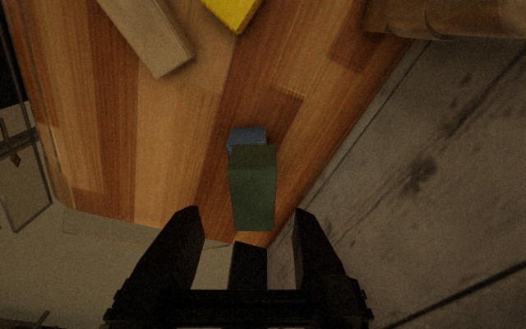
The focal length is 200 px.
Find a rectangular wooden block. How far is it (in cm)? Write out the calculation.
Pixel: (149, 41)
Endpoints: (128, 41), (170, 9)
Size in pixels = √((170 - 128)² + (41 - 9)²) = 53 px
True size ≈ 3.1 cm
Depth = focal length · true size / size in pixels = 200 · 3.1 / 53 = 11.7 cm
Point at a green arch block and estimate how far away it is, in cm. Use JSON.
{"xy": [256, 160], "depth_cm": 12.4}
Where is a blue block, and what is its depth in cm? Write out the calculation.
Pixel: (253, 132)
Endpoints: (226, 144), (266, 139)
Size in pixels = √((266 - 226)² + (144 - 139)²) = 40 px
True size ≈ 2.9 cm
Depth = focal length · true size / size in pixels = 200 · 2.9 / 40 = 14.5 cm
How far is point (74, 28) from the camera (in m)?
0.128
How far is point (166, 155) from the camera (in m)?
0.183
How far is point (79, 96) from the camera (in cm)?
15.3
